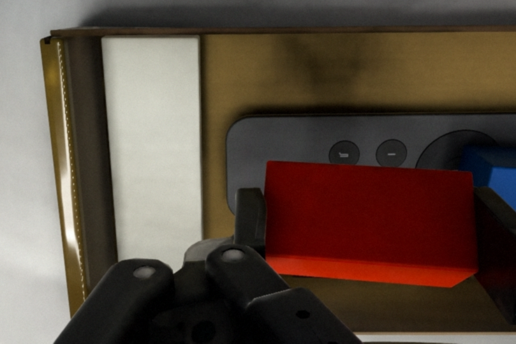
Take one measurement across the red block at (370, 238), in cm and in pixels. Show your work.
Actual size: about 3.6 cm
Endpoints: (368, 280), (375, 165)
Apparent size = sqrt((375 - 368)^2 + (280 - 165)^2) = 115 px
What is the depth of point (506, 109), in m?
0.23
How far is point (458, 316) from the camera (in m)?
0.23
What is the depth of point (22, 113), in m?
0.24
